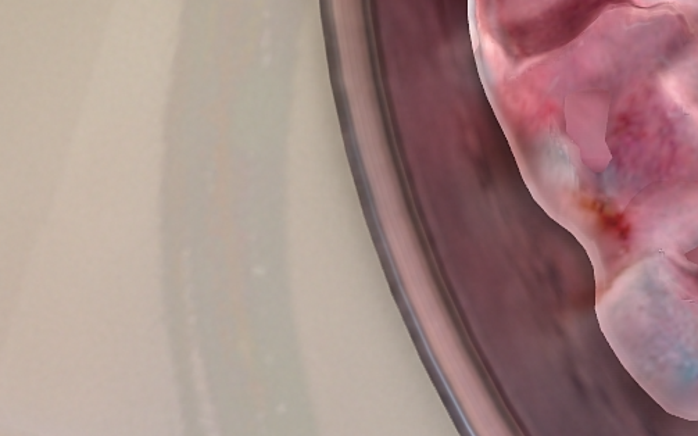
Q1. What is the depth value of pixel 61,70, in centimetres?
A1. The depth is 19.3 cm.

Q2. How far does the camera sit from pixel 589,11, in centimetres?
A2. 15.8 cm or so.

Q3. Using depth, how far is pixel 554,383 from pixel 589,11, in centimetres?
A3. Estimated: 5.3 cm.

Q4. distance from camera to pixel 437,250, in centimetres?
A4. I'd say 13.2 cm.

Q5. Pixel 61,70 to pixel 437,250, how far, in centimetres?
A5. My estimate is 8.9 cm.

